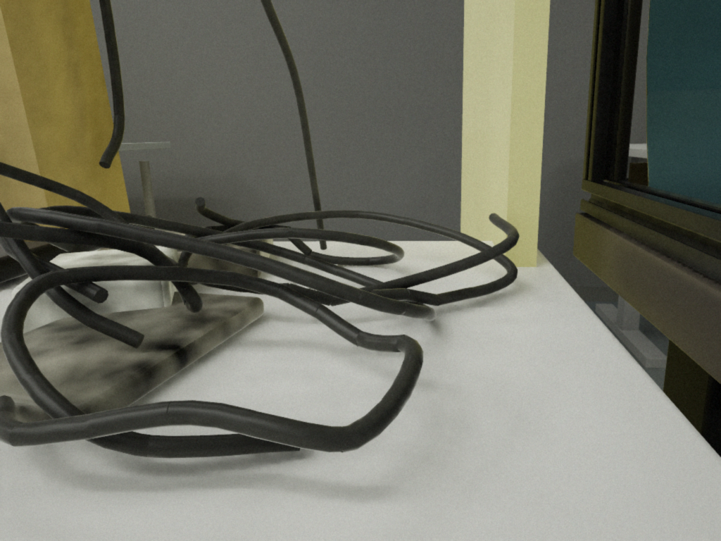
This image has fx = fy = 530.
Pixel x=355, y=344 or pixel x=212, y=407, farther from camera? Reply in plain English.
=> Pixel x=355, y=344 sits farther back.
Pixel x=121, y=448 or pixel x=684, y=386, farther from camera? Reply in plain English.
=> Pixel x=684, y=386 sits farther back.
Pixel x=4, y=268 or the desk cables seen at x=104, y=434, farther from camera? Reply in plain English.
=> Pixel x=4, y=268 sits farther back.
